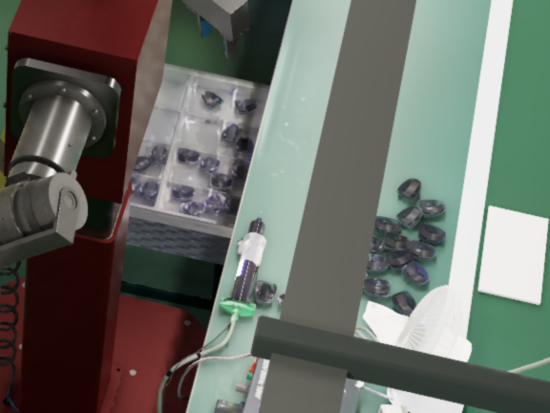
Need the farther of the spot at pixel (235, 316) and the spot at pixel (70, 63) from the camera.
the spot at pixel (235, 316)
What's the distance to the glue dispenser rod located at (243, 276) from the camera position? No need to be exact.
2.7 m
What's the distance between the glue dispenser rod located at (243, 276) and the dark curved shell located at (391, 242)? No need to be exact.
0.3 m
